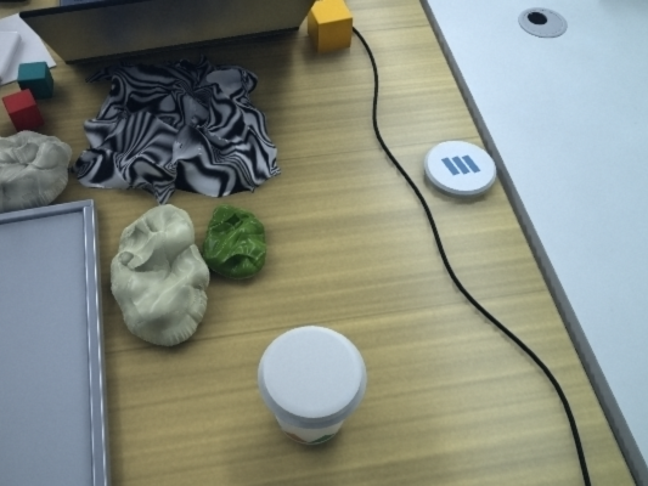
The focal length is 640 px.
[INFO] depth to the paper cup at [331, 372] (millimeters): 457
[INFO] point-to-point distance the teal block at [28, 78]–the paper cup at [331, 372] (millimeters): 487
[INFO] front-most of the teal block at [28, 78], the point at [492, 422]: point at [492, 422]
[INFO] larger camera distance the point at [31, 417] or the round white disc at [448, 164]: round white disc at [448, 164]
